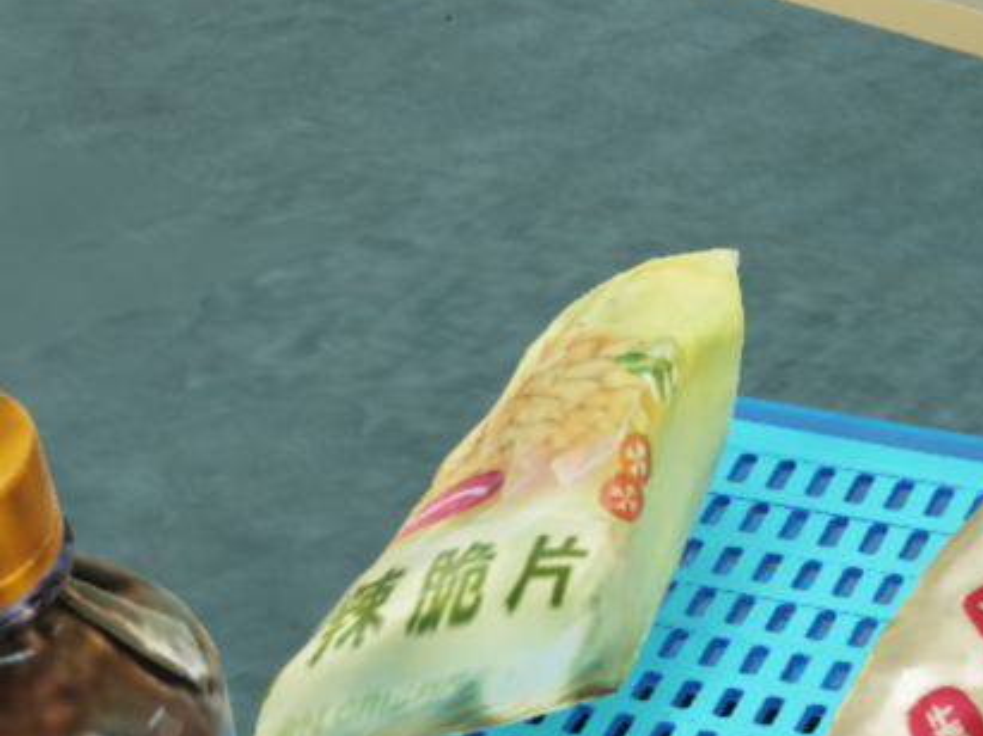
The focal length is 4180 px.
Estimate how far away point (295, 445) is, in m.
0.937
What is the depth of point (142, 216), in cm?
101.4
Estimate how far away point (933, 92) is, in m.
1.029
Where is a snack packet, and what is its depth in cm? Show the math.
Position in the image: (627, 438)
Endpoints: (433, 484), (640, 645)
Size in the image = √((640 - 433)² + (645 - 484)²) = 262 px
Physical size ≈ 4.3 cm
Depth = focal length · physical size / size in the image = 4180 · 4.3 / 262 = 68.6 cm
